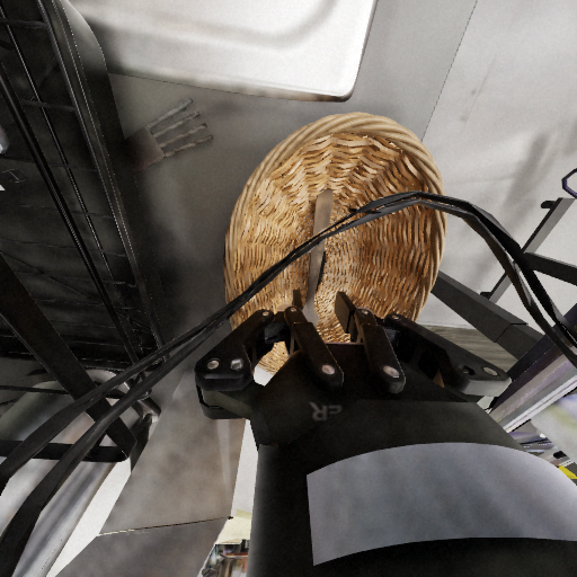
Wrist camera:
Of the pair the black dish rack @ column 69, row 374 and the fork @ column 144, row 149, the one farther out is the fork.
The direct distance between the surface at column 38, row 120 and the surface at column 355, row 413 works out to 243 mm.
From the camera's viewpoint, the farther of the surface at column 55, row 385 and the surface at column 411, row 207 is the surface at column 55, row 385.
